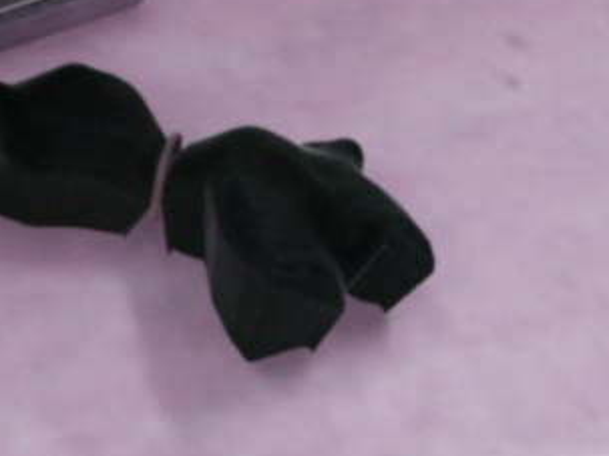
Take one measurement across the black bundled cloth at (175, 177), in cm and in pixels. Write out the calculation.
True size ≈ 13.2 cm
Endpoints: (14, 82), (393, 305)
Size in pixels = √((393 - 14)² + (305 - 82)²) = 440 px
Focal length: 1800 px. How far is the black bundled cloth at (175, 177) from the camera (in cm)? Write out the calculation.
Distance = focal length × true size / size in pixels = 1800 × 13.2 / 440 = 54.0 cm
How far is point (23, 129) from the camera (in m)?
0.524
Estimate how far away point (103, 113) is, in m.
0.530
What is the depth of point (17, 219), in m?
0.545
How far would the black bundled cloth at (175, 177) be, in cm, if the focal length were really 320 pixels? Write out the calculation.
Distance = focal length × true size / size in pixels = 320 × 13.2 / 440 = 9.6 cm
